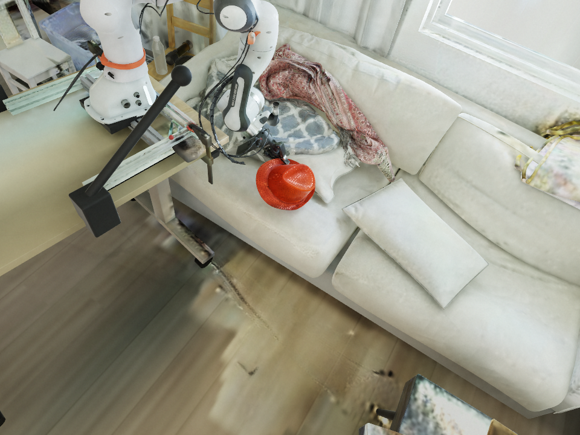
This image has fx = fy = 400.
Query: What depth would a depth sensor at the camera report for the spot at x=399, y=83?
(1) 8.1 feet (2) 5.4 feet
Result: 2
Query: Need depth of the sofa cushion @ x=553, y=225 from the camera.
(1) 2.6 feet (2) 5.2 feet
Result: 2
Query: Estimate how far from the lens the hat @ x=277, y=184 is.
(1) 4.8 feet (2) 1.0 feet (3) 2.2 feet
Result: 1
Query: Please tell me the depth of the spot at x=176, y=227 as seen from the camera.
(1) 6.1 feet (2) 1.3 feet (3) 3.7 feet (4) 2.2 feet
Result: 1
Query: Which is farther from the spot the photo was taken from, the cream back cushion @ x=408, y=133 or the wooden chair @ x=193, y=29?
(1) the wooden chair (2) the cream back cushion
Result: 1
Query: Depth to the spot at x=373, y=258, please.
(1) 16.9 feet (2) 9.3 feet (3) 30.8 feet (4) 5.1 feet
Result: 4
Query: Range to the white couch pillow @ x=388, y=210?
(1) 1.7 feet (2) 1.0 feet (3) 5.3 feet (4) 3.0 feet
Result: 3
